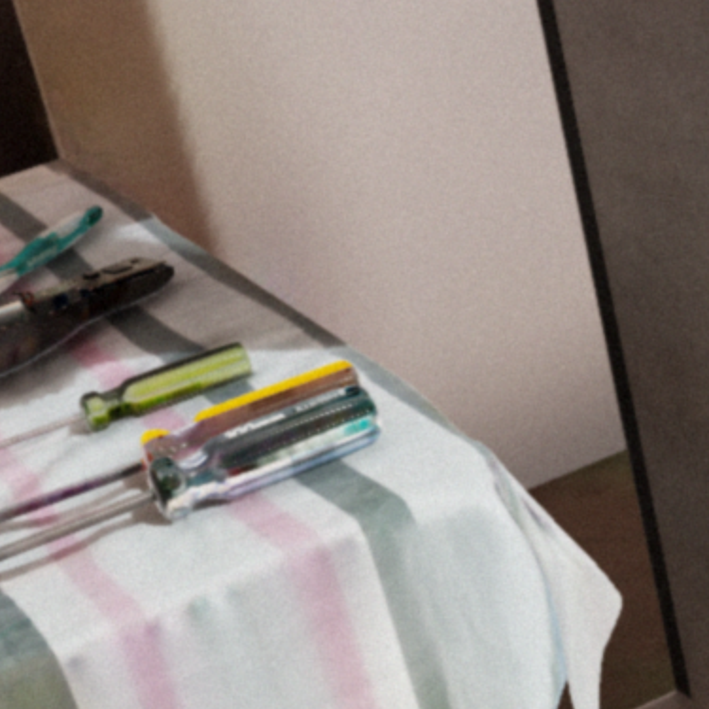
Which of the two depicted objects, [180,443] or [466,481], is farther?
[180,443]

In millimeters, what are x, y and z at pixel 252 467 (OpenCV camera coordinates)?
(-34, 38, 680)

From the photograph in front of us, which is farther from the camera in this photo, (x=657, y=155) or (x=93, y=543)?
(x=657, y=155)

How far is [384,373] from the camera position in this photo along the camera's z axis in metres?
0.762

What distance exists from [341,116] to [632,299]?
3.310 ft

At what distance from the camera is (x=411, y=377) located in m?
2.110

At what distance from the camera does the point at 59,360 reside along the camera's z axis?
868 millimetres

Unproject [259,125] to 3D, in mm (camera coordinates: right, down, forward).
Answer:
(-92, -223, 1975)

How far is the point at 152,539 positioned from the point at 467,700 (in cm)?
11.8

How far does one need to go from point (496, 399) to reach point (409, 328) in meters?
0.136

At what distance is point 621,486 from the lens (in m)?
2.154

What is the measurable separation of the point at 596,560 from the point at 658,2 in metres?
1.177

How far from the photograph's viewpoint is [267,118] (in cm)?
197.6

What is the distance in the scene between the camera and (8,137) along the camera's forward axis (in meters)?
1.896

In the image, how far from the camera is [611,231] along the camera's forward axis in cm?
102.5

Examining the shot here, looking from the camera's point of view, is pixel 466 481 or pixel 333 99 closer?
pixel 466 481

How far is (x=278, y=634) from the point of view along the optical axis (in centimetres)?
63.9
